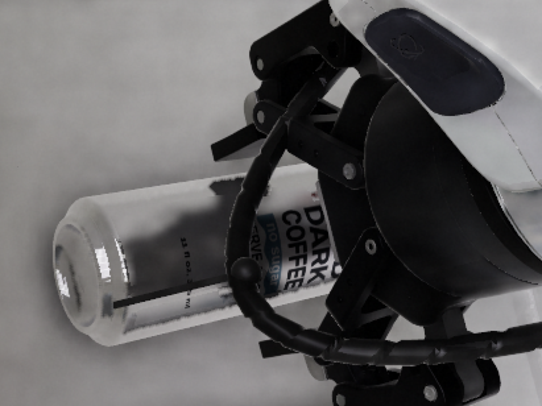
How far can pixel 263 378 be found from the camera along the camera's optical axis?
445 millimetres

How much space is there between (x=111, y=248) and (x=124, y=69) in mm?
109

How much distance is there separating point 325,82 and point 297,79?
0.015 m

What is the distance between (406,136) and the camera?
28.7 cm

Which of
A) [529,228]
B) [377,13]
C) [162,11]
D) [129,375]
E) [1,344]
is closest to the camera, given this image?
[377,13]

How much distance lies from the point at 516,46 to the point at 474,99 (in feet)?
0.052

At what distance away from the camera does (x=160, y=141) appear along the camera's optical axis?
0.445 metres

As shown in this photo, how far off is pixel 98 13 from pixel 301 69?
0.109 metres

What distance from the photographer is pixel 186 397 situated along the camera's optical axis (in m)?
0.422

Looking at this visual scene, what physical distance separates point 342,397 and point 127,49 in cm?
18.1

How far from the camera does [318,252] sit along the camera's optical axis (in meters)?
0.408

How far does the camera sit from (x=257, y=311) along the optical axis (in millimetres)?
319

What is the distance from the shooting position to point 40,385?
1.278 ft

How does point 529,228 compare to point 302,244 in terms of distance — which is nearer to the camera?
point 529,228

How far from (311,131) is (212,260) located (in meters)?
0.065

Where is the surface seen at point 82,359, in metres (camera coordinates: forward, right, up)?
(0.402, -0.074, -0.061)

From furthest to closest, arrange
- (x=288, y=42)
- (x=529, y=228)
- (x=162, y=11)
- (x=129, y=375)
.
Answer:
(x=162, y=11), (x=129, y=375), (x=288, y=42), (x=529, y=228)

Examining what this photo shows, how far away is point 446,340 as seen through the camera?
1.032ft

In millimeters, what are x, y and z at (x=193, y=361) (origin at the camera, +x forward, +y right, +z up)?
(428, -33, -67)

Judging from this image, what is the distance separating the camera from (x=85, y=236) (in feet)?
1.207

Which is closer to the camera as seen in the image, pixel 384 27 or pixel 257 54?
pixel 384 27

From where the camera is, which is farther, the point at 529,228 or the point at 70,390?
the point at 70,390

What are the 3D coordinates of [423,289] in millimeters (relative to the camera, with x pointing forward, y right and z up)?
(324, 48, -27)
